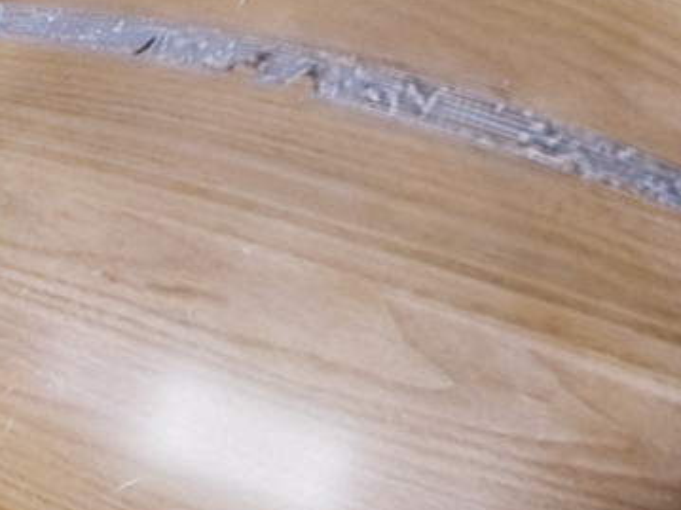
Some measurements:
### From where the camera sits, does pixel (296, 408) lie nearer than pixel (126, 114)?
yes

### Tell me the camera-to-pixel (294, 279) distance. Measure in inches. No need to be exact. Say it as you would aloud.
nine inches

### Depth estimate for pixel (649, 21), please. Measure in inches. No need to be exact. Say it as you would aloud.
nine inches

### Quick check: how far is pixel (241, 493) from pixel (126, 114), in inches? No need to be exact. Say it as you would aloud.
seven inches

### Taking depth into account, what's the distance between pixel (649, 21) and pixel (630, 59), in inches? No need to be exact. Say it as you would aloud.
one inch

